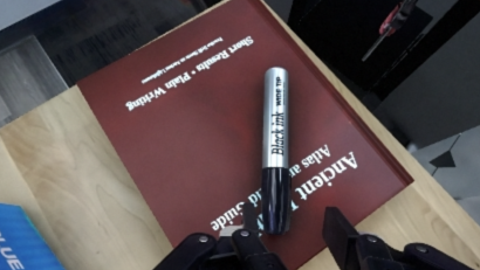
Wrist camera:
Prompt: Not the length, the width: how wide is the marker near (280, 130)? I need it in cm.
Response: roughly 2.0 cm

